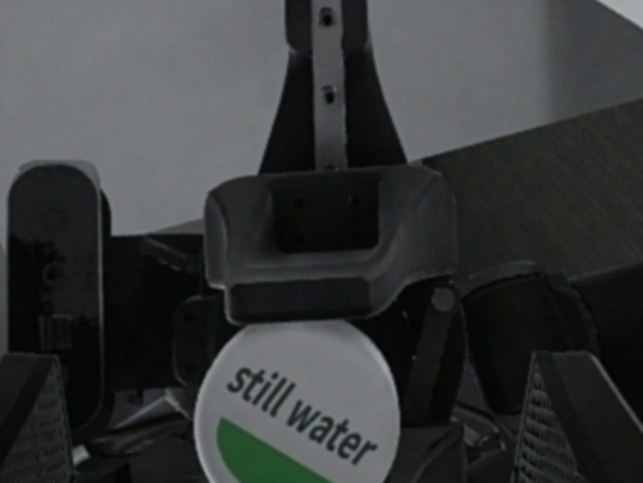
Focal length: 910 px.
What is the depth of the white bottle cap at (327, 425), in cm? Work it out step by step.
True size ≈ 3.0 cm
Opposite edges: (194, 425), (399, 425)
Size in pixels = 399 − 194 = 205 px
Depth = focal length × true size / size in pixels = 910 × 3.0 / 205 = 13.3 cm
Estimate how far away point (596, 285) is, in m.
0.548
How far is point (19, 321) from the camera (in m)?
0.239
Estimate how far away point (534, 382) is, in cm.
10.0
